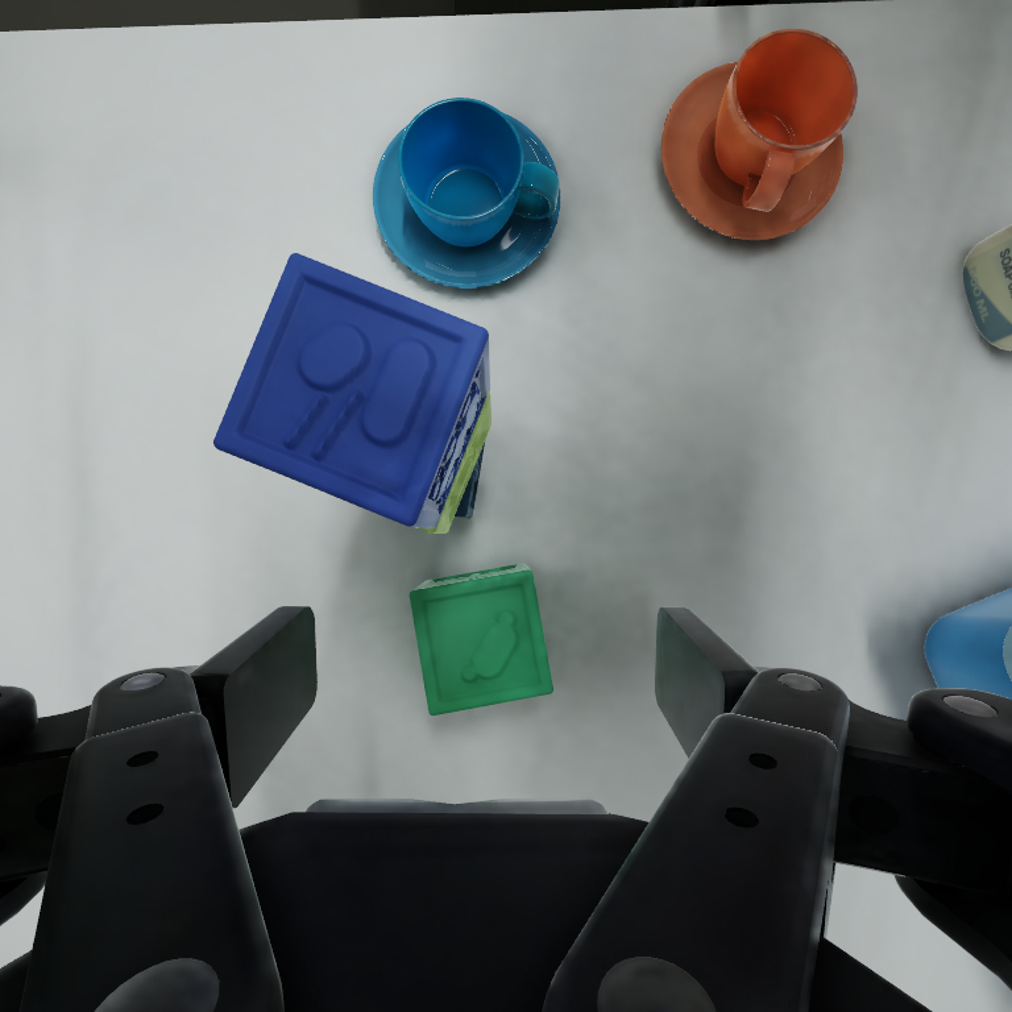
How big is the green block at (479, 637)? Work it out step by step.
Actual span ≈ 5.8 cm
Endpoints: (468, 573), (491, 704)
Span in pixels = sqrt((491 - 468)^2 + (704 - 573)^2) = 133 px
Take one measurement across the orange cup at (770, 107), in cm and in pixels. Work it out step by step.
Actual span ≈ 5.6 cm
Endpoints: (732, 73), (820, 153)
Span in pixels = sqrt((820 - 732)^2 + (153 - 73)^2) = 119 px
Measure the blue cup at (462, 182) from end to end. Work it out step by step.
Actual span ≈ 5.9 cm
Endpoints: (420, 218), (519, 134)
Span in pixels = sqrt((519 - 420)^2 + (218 - 134)^2) = 130 px
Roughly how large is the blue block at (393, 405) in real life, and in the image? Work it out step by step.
Actual span ≈ 6.3 cm
Endpoints: (251, 348), (471, 437)
Span in pixels = sqrt((471 - 251)^2 + (437 - 348)^2) = 237 px
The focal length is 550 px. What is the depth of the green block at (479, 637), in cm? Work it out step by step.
Depth = focal length * actual span / span in pixels = 550 * 5.8 / 133 = 24.0 cm
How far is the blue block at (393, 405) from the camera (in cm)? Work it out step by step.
Depth = focal length * actual span / span in pixels = 550 * 6.3 / 237 = 14.6 cm
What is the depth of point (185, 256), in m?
0.295
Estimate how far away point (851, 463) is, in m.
0.296
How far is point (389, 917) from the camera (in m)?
0.041
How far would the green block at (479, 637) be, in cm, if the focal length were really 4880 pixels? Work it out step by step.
Depth = focal length * actual span / span in pixels = 4880 * 5.8 / 133 = 212.8 cm
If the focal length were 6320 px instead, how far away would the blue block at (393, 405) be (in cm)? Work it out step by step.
Depth = focal length * actual span / span in pixels = 6320 * 6.3 / 237 = 168.0 cm
